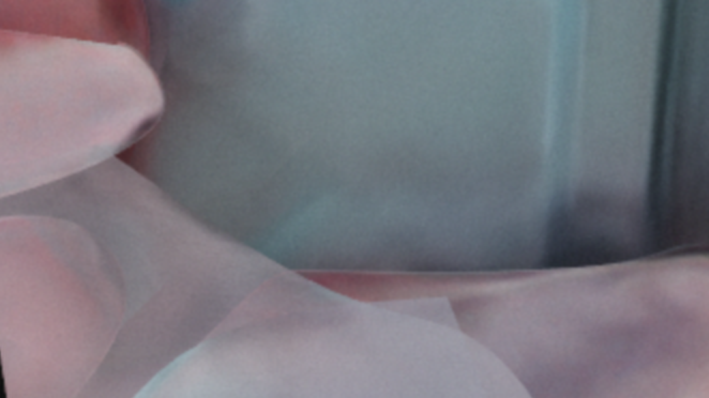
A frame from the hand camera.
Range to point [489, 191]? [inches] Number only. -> 13.0
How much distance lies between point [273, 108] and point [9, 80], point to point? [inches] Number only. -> 2.7
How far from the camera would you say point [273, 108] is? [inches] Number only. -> 12.9
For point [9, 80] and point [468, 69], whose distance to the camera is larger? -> point [468, 69]
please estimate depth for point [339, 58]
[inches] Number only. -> 12.8
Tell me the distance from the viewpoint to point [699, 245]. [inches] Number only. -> 12.3
